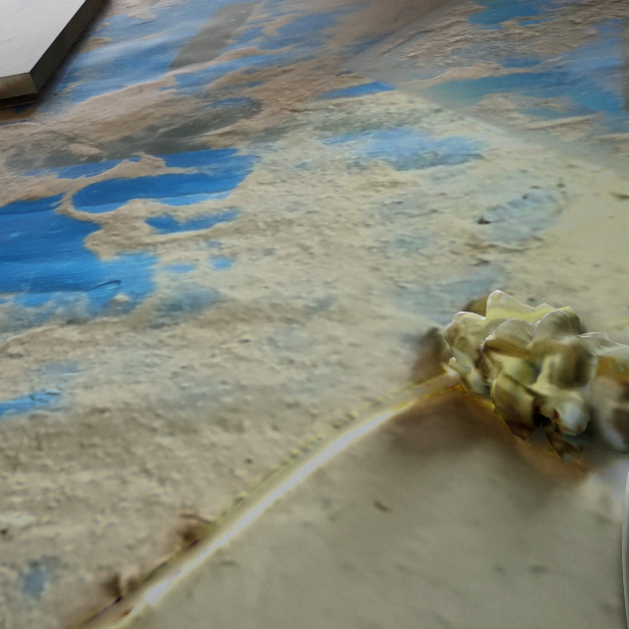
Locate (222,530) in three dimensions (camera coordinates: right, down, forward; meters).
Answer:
(-0.040, 0.094, 0.416)

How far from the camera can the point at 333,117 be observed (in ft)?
2.444

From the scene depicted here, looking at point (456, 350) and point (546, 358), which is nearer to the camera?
point (546, 358)

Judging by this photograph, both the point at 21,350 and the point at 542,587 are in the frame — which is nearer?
the point at 542,587

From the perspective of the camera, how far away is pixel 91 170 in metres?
0.759

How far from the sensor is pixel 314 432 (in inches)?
17.91

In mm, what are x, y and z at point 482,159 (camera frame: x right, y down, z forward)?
(112, -103, 639)

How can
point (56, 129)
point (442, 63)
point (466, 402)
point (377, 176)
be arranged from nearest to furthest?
point (466, 402), point (377, 176), point (442, 63), point (56, 129)

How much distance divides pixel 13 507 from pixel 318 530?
155mm

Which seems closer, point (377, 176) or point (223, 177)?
point (377, 176)

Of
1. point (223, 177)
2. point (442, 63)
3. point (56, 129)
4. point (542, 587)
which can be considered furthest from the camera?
point (56, 129)

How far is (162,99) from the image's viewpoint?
840 millimetres

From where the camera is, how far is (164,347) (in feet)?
1.768

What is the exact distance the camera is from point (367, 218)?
608mm

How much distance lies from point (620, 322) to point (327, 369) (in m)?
0.148

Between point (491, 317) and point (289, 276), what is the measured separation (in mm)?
139

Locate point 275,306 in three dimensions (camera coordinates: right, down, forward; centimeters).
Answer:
(-2.2, -0.5, 54.6)

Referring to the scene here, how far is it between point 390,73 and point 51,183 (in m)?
0.289

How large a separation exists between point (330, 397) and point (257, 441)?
43 mm

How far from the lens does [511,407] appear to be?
43.1 centimetres

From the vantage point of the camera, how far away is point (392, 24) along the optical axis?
885mm

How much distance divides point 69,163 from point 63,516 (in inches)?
16.05

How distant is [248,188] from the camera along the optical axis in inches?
26.55
